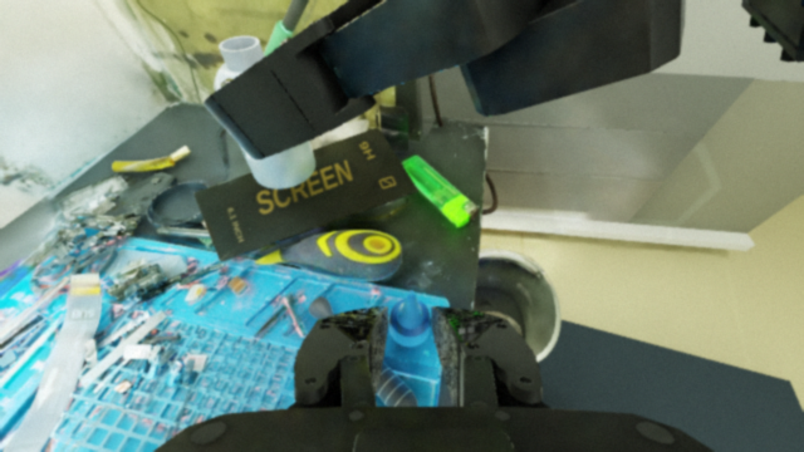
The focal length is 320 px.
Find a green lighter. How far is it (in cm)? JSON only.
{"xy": [455, 201], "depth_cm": 25.5}
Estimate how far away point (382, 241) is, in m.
0.202
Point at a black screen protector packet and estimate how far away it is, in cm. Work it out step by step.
Pixel: (327, 195)
Edge pixels: (207, 227), (398, 159)
Size in the image = sqrt((398 - 207)**2 + (227 - 159)**2) = 203 px
Physical size ~ 14.6 cm
Distance = focal length * physical size / size in the image = 320 * 14.6 / 203 = 23.0 cm
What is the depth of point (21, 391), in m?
0.172
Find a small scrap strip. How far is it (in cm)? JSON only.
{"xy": [147, 329], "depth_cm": 19.2}
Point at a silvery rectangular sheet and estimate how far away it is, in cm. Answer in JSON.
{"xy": [77, 204], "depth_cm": 26.9}
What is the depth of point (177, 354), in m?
0.187
